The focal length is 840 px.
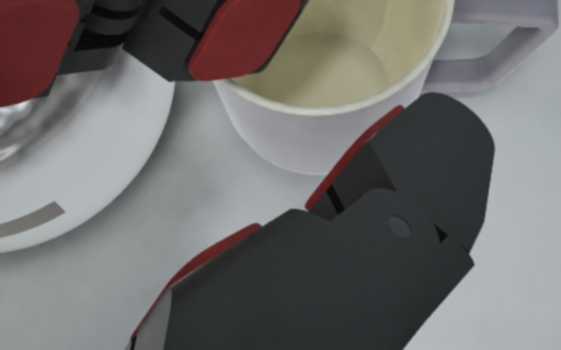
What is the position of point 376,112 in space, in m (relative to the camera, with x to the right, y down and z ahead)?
(0.032, -0.021, 0.282)

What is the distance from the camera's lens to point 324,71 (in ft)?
1.237

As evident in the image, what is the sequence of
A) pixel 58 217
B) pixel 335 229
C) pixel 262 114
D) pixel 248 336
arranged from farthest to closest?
1. pixel 58 217
2. pixel 262 114
3. pixel 335 229
4. pixel 248 336

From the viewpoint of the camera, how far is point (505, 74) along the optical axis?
330mm

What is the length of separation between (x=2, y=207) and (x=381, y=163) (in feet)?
0.577

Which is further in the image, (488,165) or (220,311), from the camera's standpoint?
(488,165)

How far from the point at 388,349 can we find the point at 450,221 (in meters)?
0.048

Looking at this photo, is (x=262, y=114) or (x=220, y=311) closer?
(x=220, y=311)

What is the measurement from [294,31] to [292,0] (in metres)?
0.142

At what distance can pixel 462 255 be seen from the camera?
189mm

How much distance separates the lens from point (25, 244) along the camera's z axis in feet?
1.160

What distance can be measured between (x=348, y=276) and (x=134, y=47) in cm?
10.7

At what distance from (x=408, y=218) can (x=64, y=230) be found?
0.206 meters

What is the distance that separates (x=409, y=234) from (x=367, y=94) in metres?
0.194

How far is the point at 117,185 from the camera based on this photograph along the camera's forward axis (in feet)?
1.168

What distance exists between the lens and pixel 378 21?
363mm

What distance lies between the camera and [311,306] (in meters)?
0.157

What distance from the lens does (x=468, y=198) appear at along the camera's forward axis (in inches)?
8.16

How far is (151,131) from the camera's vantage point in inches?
14.14

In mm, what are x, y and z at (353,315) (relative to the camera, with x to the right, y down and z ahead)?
(14, 27, 161)

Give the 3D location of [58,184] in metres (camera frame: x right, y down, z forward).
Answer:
(-0.085, 0.004, 0.324)

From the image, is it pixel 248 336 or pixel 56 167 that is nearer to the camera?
pixel 248 336

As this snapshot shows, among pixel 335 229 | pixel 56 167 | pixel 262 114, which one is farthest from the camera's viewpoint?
pixel 56 167
